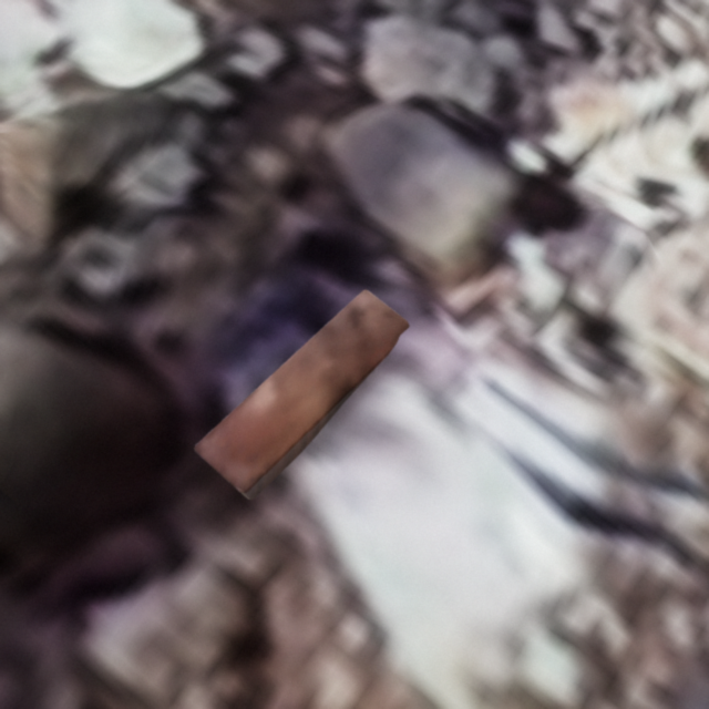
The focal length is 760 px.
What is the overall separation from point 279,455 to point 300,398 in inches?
0.51

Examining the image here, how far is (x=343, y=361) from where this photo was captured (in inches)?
6.40

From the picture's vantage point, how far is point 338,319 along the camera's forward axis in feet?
0.545

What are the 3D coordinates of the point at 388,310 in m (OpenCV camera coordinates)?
(0.007, -0.010, 0.167)

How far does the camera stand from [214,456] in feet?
0.504

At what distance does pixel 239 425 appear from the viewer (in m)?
0.156

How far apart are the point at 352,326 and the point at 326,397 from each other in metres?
0.017

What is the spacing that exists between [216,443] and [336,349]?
0.032 metres

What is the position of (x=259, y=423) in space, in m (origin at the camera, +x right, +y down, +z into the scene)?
(-0.019, 0.014, 0.157)

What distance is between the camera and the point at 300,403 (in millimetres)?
159

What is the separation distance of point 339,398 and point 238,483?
27 millimetres

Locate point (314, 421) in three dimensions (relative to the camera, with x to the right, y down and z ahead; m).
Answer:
(-0.008, 0.014, 0.157)

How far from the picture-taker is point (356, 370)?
16.2 cm

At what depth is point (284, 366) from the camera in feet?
0.531

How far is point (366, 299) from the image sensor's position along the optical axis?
0.552 ft

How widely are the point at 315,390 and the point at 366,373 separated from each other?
0.011 metres

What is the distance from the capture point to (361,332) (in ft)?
0.542
